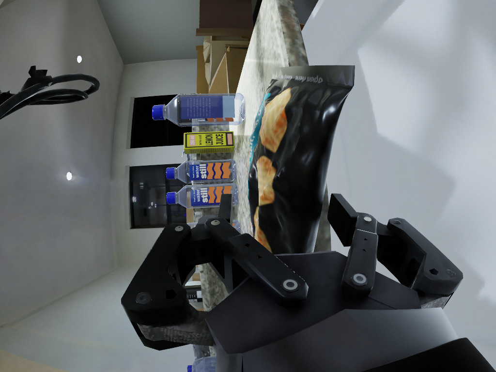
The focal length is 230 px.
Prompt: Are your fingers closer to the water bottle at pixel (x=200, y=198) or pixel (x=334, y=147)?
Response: Pixel (x=334, y=147)

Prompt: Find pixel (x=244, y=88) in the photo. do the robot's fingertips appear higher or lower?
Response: Lower

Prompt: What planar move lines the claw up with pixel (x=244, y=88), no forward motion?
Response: 2.3 cm left / 9.4 cm up

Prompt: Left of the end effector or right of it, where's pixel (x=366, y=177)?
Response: Right

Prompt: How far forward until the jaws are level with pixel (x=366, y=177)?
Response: Around 11.9 cm

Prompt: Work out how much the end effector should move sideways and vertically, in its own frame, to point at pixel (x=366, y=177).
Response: 14.2 cm right / 2.3 cm down

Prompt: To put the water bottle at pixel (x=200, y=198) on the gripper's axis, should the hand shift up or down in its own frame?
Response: Down

